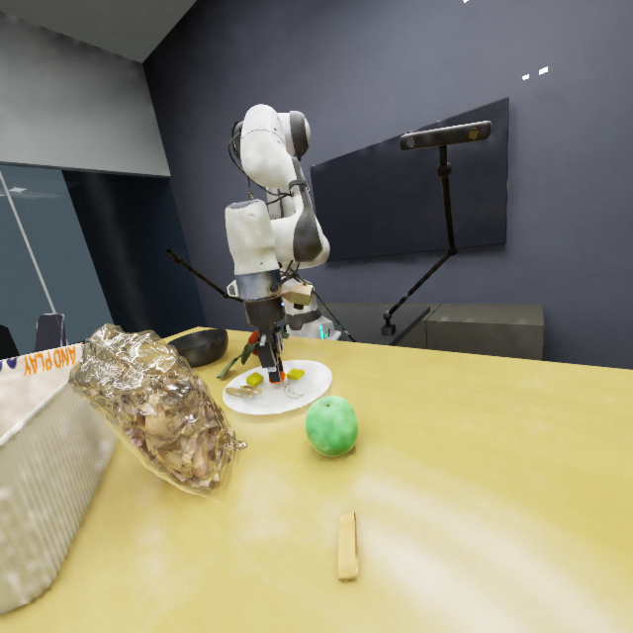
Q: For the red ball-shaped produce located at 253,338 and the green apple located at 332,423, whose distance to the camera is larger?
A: the red ball-shaped produce
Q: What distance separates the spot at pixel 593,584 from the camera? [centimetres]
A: 21.9 centimeters
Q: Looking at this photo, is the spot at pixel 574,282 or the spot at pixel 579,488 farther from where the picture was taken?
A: the spot at pixel 574,282
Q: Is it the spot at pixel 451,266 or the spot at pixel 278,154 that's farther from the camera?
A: the spot at pixel 451,266
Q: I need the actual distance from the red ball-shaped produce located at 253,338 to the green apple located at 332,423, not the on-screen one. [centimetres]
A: 44.3 centimeters
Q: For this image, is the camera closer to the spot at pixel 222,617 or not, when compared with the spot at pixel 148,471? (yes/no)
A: yes
